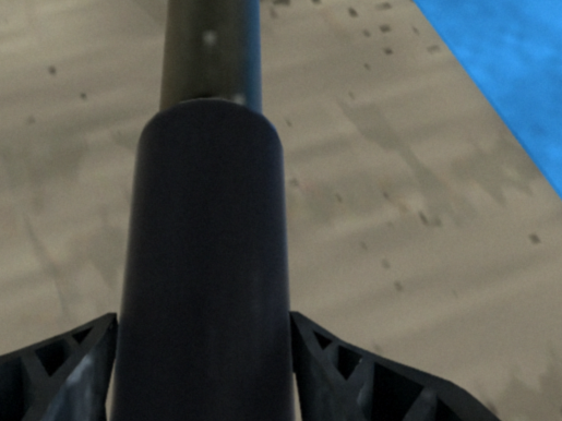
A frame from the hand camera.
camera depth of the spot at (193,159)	12 cm
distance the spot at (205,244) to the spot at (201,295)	1 cm
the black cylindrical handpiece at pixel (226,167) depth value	12 cm
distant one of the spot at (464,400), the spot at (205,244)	the spot at (205,244)
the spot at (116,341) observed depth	12 cm
